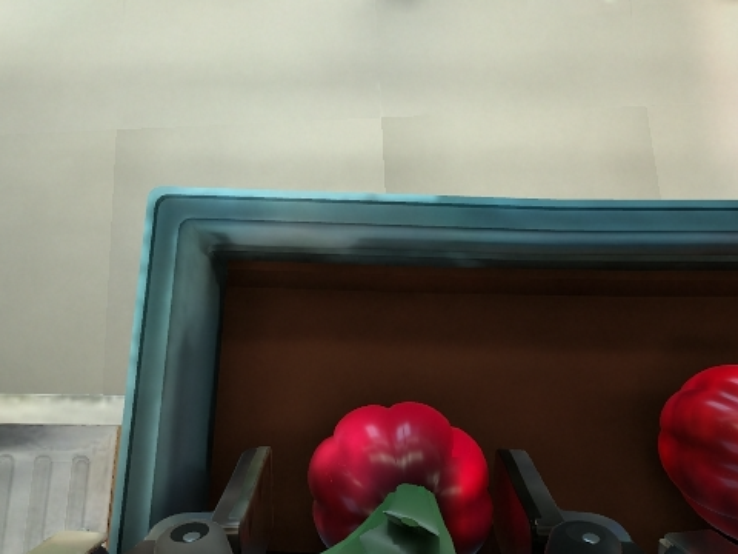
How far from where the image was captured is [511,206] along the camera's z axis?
0.538 feet

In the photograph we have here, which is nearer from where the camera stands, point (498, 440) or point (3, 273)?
point (498, 440)

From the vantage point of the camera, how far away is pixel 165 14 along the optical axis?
1.023 metres

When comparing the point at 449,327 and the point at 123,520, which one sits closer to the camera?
the point at 123,520

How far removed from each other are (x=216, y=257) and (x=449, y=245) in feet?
0.221

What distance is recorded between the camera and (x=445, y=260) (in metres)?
0.185

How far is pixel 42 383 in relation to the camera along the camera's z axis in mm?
889

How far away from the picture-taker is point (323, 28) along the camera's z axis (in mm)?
1013

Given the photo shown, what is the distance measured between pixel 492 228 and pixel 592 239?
0.092 ft

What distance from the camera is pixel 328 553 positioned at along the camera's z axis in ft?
0.399

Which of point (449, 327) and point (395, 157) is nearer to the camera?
point (449, 327)

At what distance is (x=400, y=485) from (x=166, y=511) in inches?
2.32

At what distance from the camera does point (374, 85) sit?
0.988 metres

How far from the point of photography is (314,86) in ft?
3.245

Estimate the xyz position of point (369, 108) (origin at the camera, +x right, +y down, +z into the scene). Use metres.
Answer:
(0.001, -0.255, 0.979)

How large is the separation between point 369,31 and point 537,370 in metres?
0.922

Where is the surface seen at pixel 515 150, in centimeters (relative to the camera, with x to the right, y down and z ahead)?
(21.9, -18.9, 96.0)

